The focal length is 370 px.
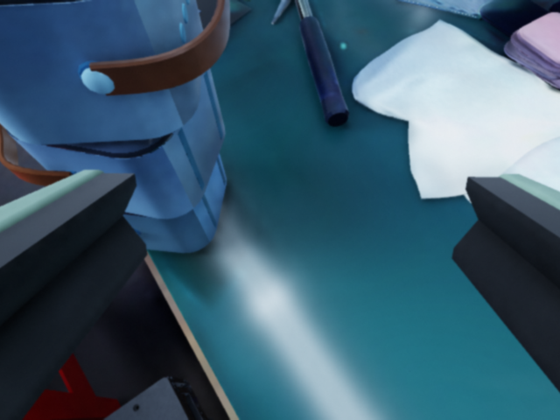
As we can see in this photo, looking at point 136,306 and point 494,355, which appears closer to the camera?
point 494,355

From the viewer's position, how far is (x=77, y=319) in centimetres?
6.4

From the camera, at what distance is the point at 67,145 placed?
0.548ft

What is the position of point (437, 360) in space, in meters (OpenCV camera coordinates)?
(0.107, 0.103, 0.248)

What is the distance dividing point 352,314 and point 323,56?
240 millimetres

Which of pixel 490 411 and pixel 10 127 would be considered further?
pixel 490 411

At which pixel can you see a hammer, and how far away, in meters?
[309, 24], 0.374 meters

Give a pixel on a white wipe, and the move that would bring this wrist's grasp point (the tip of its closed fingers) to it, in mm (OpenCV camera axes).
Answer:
[432,73], offset (148, -134, 264)

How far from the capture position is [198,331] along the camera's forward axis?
262 millimetres

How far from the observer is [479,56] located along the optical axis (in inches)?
14.71

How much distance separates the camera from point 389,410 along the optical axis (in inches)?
9.27

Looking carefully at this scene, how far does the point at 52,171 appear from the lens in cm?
18.9

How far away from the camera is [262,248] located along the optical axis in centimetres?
29.0

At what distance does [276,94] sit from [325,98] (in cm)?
5.5

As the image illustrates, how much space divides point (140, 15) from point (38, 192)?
0.242 feet

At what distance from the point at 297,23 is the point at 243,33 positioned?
0.061 m

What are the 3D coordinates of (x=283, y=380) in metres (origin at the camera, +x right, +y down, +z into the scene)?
(0.002, 0.114, 0.246)

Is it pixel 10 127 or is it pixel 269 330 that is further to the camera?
pixel 269 330

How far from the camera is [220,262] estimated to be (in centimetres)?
28.5
